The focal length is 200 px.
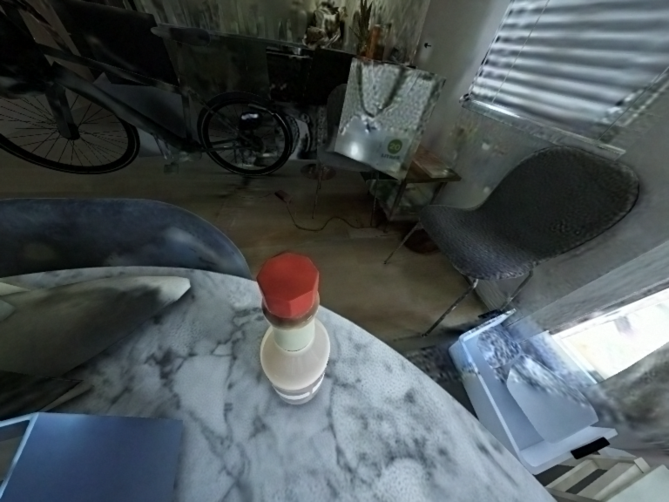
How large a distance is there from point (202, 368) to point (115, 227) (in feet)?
0.80

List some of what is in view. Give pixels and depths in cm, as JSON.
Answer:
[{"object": "chair", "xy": [520, 228], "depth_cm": 89.8}, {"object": "sauce bottle", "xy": [287, 368], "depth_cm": 11.7}, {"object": "tote bag", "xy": [370, 130], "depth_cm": 109.3}, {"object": "bicycle", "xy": [15, 69], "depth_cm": 91.1}]

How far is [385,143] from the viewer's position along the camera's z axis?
43.87 inches

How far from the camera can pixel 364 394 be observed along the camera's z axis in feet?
0.65

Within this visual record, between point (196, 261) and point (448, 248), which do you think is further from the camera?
point (448, 248)

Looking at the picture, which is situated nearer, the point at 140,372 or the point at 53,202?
the point at 140,372

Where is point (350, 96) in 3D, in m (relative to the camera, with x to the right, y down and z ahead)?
(0.086, -0.829, 1.055)

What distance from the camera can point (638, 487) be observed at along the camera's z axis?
1.661ft

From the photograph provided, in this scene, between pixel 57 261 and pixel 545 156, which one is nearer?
pixel 57 261

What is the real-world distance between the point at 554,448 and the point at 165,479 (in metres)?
1.19

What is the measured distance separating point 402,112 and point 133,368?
127.6 centimetres

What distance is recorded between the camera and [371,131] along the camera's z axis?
1.09 m

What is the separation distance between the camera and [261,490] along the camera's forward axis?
5.94 inches

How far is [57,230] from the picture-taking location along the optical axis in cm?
26.9

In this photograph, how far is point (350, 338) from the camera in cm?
23.6

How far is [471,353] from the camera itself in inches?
38.39

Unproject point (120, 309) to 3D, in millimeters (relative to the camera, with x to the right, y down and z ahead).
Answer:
(-230, 63, 212)

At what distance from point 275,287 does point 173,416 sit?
0.20 m
